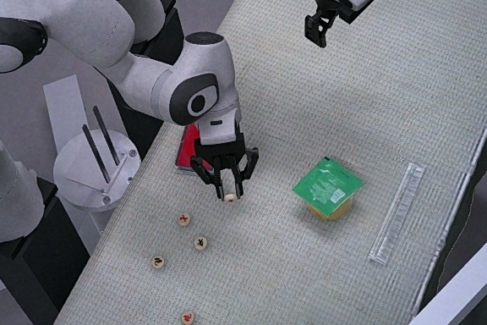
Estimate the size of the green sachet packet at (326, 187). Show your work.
Real span ≈ 10.0 cm
Opposite edges: (310, 204), (346, 168)
Span in the image = √((346 - 310)² + (204 - 168)²) = 51 px
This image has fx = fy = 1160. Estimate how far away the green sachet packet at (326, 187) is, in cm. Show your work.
Distance = focal length · real span / span in the image = 1160 · 10.0 / 51 = 227.5 cm
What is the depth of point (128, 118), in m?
2.783
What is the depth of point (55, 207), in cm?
232.1
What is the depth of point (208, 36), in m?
2.041
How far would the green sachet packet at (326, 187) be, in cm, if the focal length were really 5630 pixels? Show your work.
Distance = focal length · real span / span in the image = 5630 · 10.0 / 51 = 1103.9 cm
